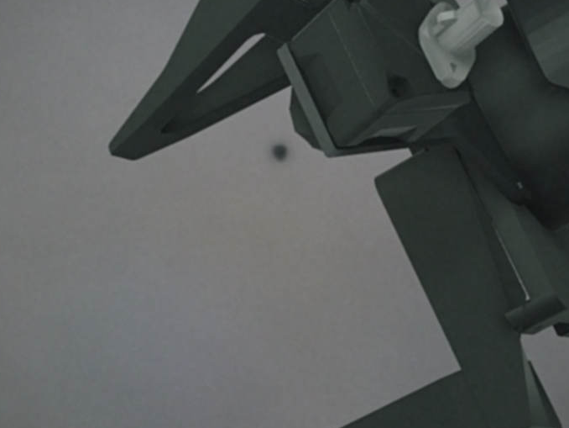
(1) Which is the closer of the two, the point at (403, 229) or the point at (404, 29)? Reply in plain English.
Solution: the point at (404, 29)
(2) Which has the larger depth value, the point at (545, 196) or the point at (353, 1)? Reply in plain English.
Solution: The point at (545, 196) lies farther out.
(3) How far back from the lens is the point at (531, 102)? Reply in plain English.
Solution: Somewhere near 333 millimetres.
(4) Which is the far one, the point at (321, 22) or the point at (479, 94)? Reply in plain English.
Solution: The point at (479, 94), it's more distant.
